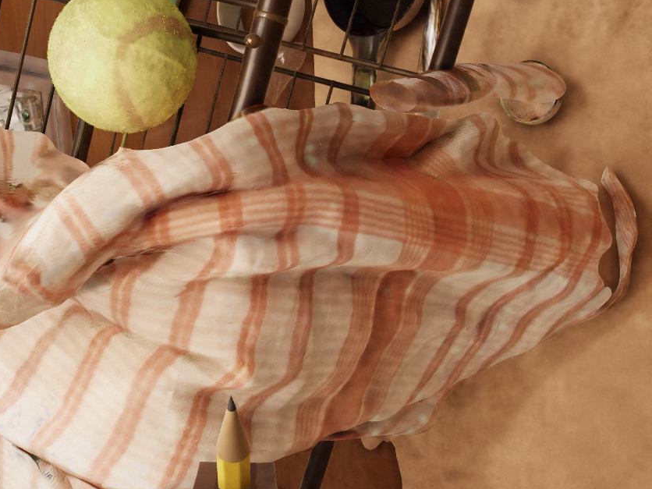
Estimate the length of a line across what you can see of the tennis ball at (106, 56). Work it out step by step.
Actual size ≈ 6.3 cm
Opposite edges: (46, 56), (197, 56)
Size in the image = 197 − 46 = 151 px
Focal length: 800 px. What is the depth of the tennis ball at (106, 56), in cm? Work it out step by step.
Depth = focal length × actual size / size in the image = 800 × 6.3 / 151 = 33.4 cm
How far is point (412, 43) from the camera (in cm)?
63.1
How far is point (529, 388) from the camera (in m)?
0.577
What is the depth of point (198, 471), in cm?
18.5
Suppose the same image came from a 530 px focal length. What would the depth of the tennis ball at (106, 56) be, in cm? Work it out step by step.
Depth = focal length × actual size / size in the image = 530 × 6.3 / 151 = 22.1 cm
